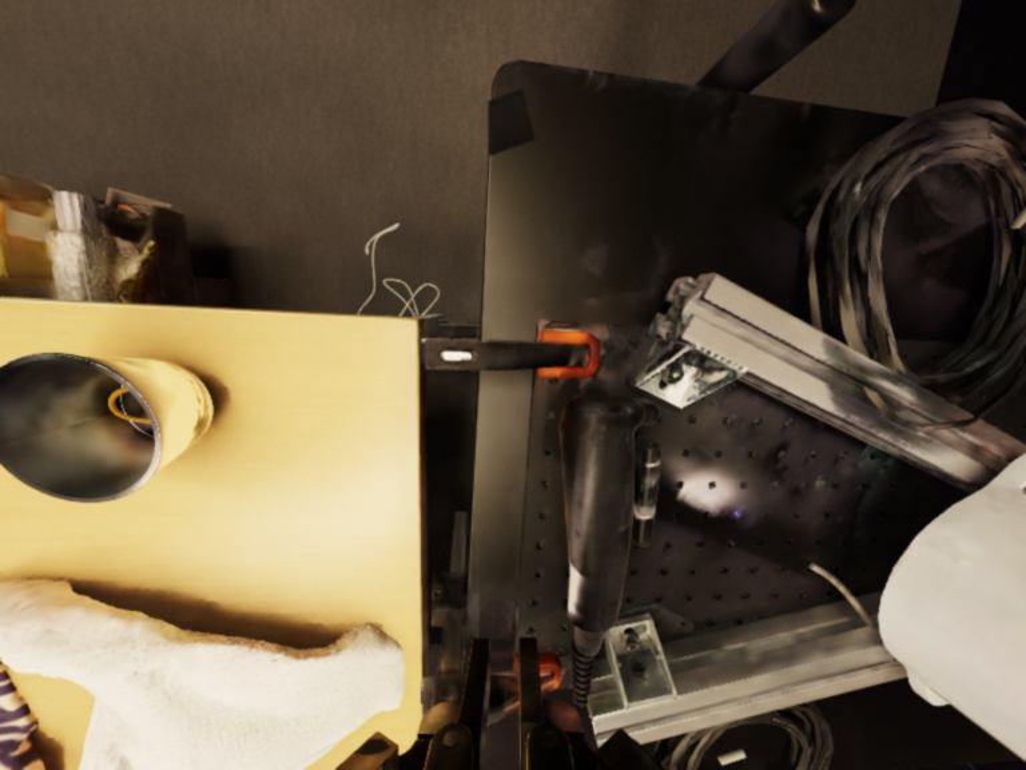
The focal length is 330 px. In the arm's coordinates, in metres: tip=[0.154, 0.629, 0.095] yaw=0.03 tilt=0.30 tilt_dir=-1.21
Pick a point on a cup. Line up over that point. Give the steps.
Cup: at (86, 465)
Going straight down, the gripper lands at: (492, 500)
Offset right in the image ~ -0.232 m
Offset up in the image ~ 0.054 m
Image right, in the arm's axes = (cos(yaw), sin(yaw)) = (cos(0.03), sin(0.03)) = (1.000, 0.030)
Image up, in the arm's axes = (-sin(yaw), cos(yaw)) = (-0.030, 1.000)
Move = offset right * image right + offset up * image up = -0.232 * (1.000, 0.030) + 0.054 * (-0.030, 1.000) = (-0.234, 0.047) m
New position = tip + move = (0.154, 0.629) + (-0.234, 0.047) = (-0.080, 0.676) m
Length of the move = sqrt((-0.234)**2 + 0.047**2) = 0.239 m
Lined up already (within 0.02 m)? 0.239 >= 0.02, so no
